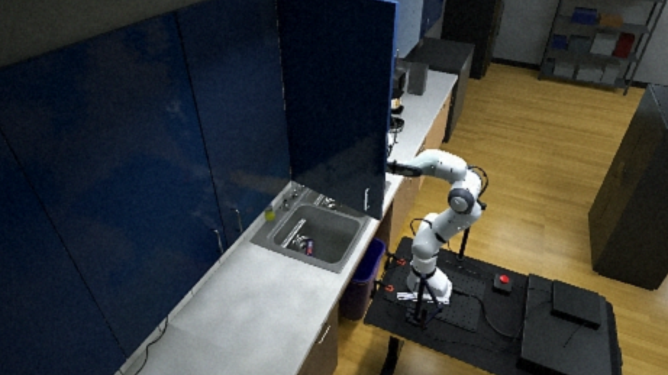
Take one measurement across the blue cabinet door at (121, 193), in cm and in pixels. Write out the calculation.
Real size ≈ 44.3 cm
Opposite edges: (48, 218), (208, 164)
Size in the image = √((208 - 48)² + (218 - 164)²) = 169 px
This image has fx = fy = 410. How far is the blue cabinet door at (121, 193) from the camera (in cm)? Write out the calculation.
Distance = focal length · real size / size in the image = 410 · 44.3 / 169 = 107.5 cm
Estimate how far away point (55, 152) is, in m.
0.800
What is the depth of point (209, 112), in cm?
118.7
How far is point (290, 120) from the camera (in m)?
1.608
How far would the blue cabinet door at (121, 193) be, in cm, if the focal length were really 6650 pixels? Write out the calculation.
Distance = focal length · real size / size in the image = 6650 · 44.3 / 169 = 1743.2 cm
